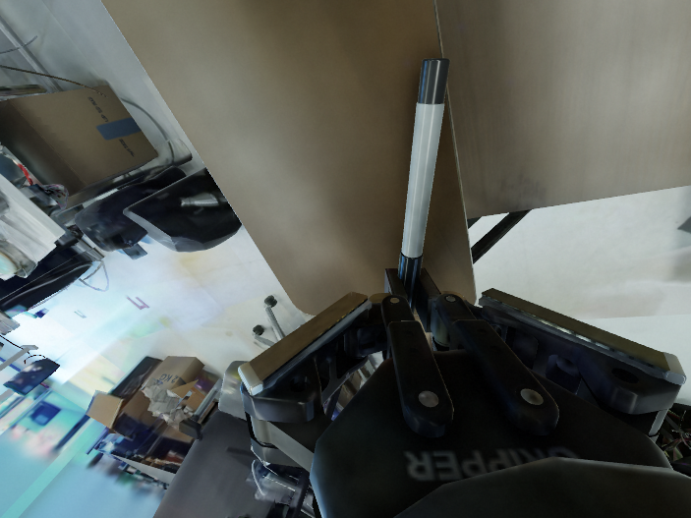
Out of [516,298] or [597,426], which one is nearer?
[597,426]

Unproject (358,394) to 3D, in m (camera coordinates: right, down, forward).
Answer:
(0.004, 0.039, 0.081)

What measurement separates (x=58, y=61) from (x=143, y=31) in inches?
63.27

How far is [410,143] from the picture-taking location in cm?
12.9

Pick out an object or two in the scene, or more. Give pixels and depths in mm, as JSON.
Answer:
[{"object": "marker", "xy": [420, 184], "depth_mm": 117}]

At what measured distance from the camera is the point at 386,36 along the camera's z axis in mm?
107

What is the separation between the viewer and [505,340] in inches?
4.86

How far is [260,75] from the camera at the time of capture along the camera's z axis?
131 millimetres

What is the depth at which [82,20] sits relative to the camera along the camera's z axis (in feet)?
3.27

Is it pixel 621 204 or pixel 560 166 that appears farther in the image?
pixel 621 204

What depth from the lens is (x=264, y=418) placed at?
8.0 cm

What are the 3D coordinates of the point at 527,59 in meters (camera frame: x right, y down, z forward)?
(0.132, -0.145, 0.189)

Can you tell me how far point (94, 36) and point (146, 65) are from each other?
54.74 inches

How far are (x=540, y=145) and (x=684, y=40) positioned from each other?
0.09m

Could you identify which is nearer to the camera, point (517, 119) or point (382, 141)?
point (382, 141)

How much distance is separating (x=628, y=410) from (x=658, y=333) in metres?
1.56

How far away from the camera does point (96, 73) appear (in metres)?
1.11

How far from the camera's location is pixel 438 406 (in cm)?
6.7
